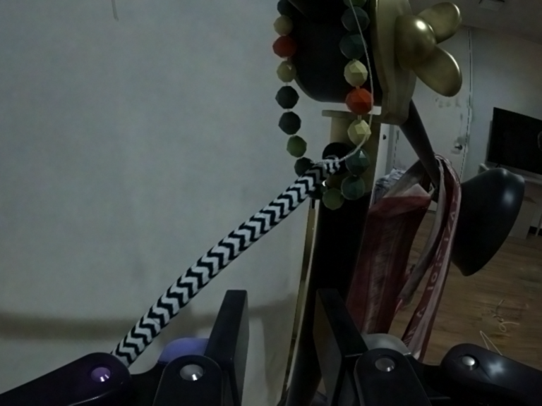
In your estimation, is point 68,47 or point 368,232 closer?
point 68,47

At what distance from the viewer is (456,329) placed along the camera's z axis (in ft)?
3.814

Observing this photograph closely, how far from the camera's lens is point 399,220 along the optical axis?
0.266m

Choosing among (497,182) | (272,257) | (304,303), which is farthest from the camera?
(304,303)

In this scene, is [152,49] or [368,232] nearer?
[152,49]

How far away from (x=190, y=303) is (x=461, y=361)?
32.8 centimetres

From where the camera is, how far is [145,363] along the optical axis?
0.244 meters

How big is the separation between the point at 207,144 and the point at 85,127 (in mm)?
151

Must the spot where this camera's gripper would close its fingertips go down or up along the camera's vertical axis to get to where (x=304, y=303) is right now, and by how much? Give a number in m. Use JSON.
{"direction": "down", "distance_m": 0.294}

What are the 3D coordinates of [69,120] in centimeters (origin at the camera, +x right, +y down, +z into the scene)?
(-15.5, -6.4, 14.4)

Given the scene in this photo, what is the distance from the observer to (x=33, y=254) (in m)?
0.131

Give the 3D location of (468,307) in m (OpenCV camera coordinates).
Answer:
(1.415, 0.749, 1.304)

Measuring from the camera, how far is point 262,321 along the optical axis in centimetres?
52.4

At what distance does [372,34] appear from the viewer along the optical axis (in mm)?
50

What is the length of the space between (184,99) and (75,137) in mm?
124

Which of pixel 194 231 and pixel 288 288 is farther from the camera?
pixel 288 288

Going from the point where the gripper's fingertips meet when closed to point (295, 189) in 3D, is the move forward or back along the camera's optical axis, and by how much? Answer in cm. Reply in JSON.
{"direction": "back", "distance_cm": 1.7}

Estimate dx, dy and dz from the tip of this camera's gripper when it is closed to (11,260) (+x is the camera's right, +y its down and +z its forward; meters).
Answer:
(-0.198, 0.004, 0.028)

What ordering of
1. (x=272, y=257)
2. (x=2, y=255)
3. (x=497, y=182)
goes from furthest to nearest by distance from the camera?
(x=272, y=257)
(x=497, y=182)
(x=2, y=255)

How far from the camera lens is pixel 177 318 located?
0.289 metres

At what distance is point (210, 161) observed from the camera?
299 millimetres

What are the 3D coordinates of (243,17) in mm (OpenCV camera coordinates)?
(-39, -259, 284)

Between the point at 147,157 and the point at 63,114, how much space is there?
0.093m

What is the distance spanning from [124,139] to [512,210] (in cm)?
47.7

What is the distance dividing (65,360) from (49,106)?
22.6cm

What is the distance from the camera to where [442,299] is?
143.3 cm

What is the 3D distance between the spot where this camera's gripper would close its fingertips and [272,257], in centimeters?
42.2
